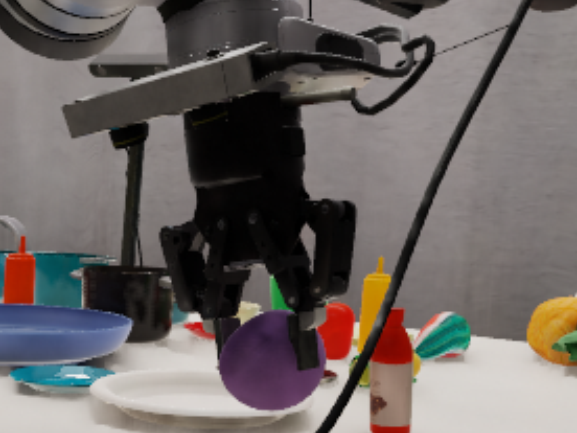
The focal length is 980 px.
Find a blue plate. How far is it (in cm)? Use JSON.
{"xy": [28, 339], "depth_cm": 89.7}
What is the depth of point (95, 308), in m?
1.126
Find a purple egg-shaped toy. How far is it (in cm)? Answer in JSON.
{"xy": [247, 358], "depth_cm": 60.3}
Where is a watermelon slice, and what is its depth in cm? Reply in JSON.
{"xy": [435, 342], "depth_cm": 112.2}
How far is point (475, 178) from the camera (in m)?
1.603
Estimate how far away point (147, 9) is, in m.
1.882
